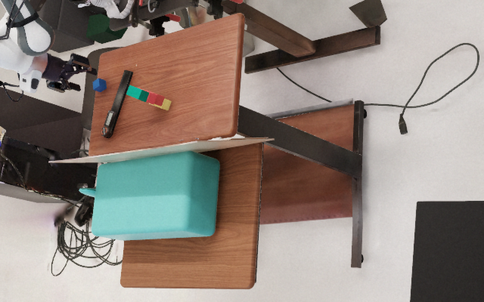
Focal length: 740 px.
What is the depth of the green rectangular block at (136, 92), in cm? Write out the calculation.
Actual size ≈ 6.3 cm
Edge pixels: (127, 89), (147, 97)
Apparent size = √((147 - 127)² + (97 - 89)²) = 22 px
Depth = focal length · actual size / apparent size = 740 · 6.3 / 22 = 211.9 cm
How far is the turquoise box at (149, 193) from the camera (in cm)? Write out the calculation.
Actual size ≈ 24.1 cm
Edge pixels: (148, 157), (152, 239)
Apparent size = √((152 - 148)² + (239 - 157)²) = 82 px
Depth = focal length · actual size / apparent size = 740 · 24.1 / 82 = 217.5 cm
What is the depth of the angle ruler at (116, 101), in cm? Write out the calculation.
Actual size ≈ 21.6 cm
Edge pixels: (105, 137), (127, 70)
Apparent size = √((127 - 105)² + (137 - 70)²) = 71 px
Depth = focal length · actual size / apparent size = 740 · 21.6 / 71 = 225.1 cm
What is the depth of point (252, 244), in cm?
198.3
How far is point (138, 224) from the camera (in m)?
2.092
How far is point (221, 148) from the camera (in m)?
2.115
